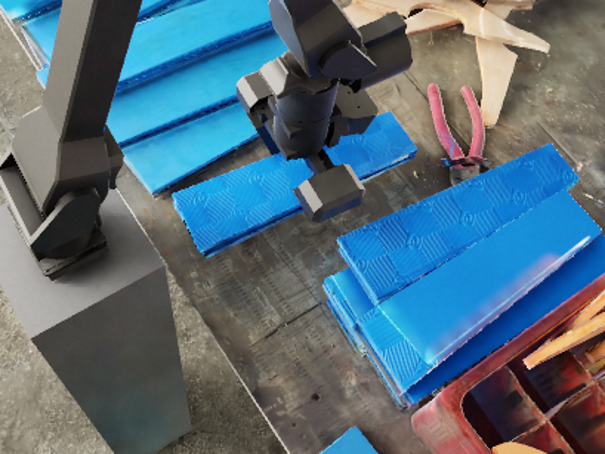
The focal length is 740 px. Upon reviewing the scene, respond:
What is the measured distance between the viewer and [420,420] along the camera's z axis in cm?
76.1

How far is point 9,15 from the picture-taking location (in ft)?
2.99

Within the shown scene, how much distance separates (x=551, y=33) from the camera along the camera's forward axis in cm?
107.2

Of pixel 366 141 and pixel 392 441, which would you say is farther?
pixel 366 141

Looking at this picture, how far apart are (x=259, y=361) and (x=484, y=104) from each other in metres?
0.46

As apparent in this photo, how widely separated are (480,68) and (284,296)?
0.44m

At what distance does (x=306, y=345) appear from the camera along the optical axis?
0.82 m

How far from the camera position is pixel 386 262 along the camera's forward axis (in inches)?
30.36

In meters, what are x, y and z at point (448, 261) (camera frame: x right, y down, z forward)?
(0.150, 0.035, 0.754)

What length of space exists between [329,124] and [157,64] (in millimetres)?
282

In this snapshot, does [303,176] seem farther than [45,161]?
Yes

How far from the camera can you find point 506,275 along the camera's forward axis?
2.465 ft

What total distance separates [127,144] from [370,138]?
0.29 meters

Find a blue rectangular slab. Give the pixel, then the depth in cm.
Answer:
(477, 272), 75.0 cm

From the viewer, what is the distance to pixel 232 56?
3.134 ft

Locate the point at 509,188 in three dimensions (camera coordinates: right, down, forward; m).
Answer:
(0.232, -0.043, 0.829)

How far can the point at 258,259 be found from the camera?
0.86m

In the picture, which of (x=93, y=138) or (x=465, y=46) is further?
(x=465, y=46)
